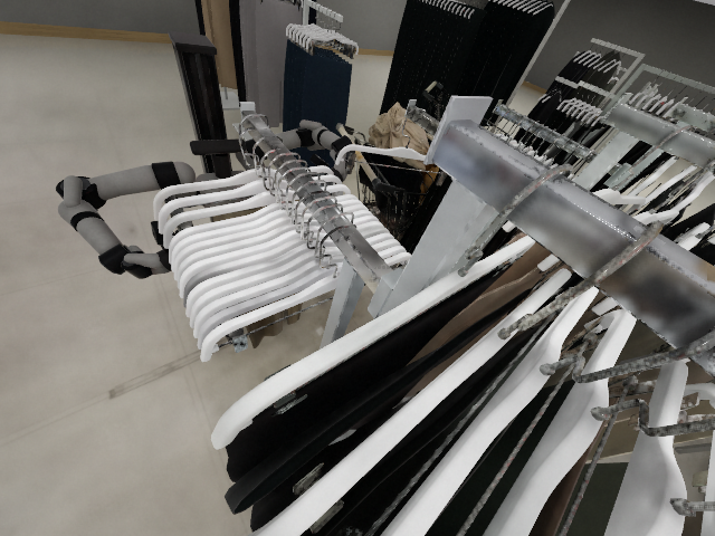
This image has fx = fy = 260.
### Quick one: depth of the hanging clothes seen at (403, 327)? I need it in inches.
9.5 inches

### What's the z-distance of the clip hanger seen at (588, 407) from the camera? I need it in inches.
6.0 inches

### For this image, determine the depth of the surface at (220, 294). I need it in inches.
13.1 inches

